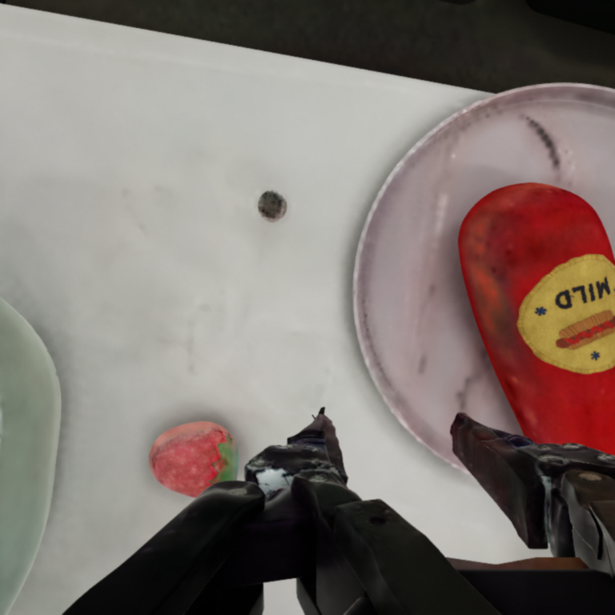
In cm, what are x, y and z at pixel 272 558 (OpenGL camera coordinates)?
(-0.7, -5.2, -9.3)

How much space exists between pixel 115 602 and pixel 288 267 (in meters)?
0.26

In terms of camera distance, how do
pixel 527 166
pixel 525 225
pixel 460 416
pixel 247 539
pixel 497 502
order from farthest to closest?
1. pixel 527 166
2. pixel 525 225
3. pixel 460 416
4. pixel 497 502
5. pixel 247 539

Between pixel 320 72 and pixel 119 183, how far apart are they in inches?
6.35

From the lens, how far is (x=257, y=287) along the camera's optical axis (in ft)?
1.05

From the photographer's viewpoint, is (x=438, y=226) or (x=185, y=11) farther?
(x=185, y=11)

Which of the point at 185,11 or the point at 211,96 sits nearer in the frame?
the point at 211,96

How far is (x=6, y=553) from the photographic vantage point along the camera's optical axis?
24.2 centimetres

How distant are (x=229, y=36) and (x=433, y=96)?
0.73m

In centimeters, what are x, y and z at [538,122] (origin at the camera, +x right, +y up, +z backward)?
(15.7, 12.6, -30.6)

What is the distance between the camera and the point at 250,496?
0.10m

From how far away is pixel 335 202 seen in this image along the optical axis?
315 millimetres

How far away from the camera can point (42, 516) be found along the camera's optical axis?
282mm

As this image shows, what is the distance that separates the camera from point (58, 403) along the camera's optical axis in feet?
0.97

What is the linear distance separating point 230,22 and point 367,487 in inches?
35.56

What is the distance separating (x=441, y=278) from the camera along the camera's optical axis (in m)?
0.31

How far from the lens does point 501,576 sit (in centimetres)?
7.3

